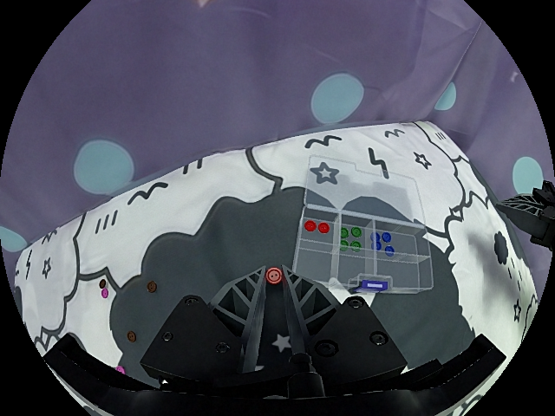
Estimate the gripper-frame move that brings the fingertips to the clear storage box located at column 346, row 194. -> 0.069 meters to the right; 0.048 meters up; 0.061 meters forward
